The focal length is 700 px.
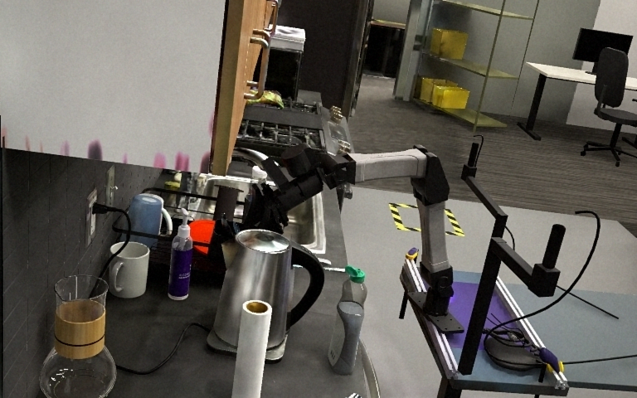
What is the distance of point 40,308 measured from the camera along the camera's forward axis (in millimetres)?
1191

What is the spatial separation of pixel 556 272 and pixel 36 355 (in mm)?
944

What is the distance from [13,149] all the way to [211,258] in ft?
2.453

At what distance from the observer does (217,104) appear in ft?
4.113

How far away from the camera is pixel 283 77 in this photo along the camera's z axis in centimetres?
335.0

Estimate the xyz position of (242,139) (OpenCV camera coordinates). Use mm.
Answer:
(-286, -223, 2621)

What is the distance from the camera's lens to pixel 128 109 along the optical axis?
0.919 metres

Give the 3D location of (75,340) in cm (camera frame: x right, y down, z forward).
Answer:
(-41.4, 24.1, 119.0)

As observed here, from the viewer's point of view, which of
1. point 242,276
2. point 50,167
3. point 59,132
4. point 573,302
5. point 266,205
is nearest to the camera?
point 59,132

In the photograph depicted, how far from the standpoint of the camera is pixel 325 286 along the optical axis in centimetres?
179.7

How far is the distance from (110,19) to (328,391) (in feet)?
2.744

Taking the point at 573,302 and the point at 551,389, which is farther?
the point at 573,302

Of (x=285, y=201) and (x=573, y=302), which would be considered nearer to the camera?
(x=285, y=201)

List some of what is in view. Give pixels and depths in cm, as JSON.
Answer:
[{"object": "white paper roll", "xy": [258, 324], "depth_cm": 122.2}, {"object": "purple pump bottle", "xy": [179, 261], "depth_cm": 158.4}, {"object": "dish soap bottle", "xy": [347, 339], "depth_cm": 140.2}, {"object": "silver electric kettle", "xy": [258, 262], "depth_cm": 138.7}, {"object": "glass coffee maker", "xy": [70, 375], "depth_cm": 120.0}]

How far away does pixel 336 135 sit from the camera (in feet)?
9.654

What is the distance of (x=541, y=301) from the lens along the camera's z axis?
84.84 inches

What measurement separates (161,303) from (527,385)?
88.6 cm

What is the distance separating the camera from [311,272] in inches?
58.23
